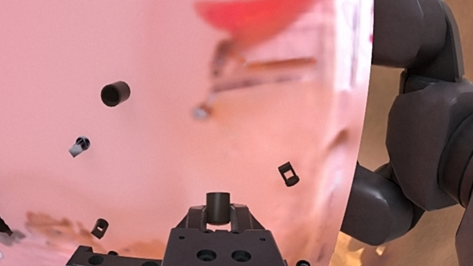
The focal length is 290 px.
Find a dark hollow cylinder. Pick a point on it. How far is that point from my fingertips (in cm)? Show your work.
Where the fingertips would meet: pixel (217, 207), depth ≈ 17.4 cm
Dark hollow cylinder: pixel (216, 201), depth ≈ 16.2 cm
Forward = object depth - fingertip depth = 16.2 - 17.4 = -1.2 cm
Right of the fingertips ≈ -0.1 cm
Down from the fingertips ≈ -0.7 cm
Total distance = √(forward² + right² + down²) = √((-1.2)² + (-0.1)² + (-0.7)²) = 1.4 cm
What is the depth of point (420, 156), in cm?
22.2
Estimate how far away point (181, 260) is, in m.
0.074
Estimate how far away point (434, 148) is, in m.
0.205
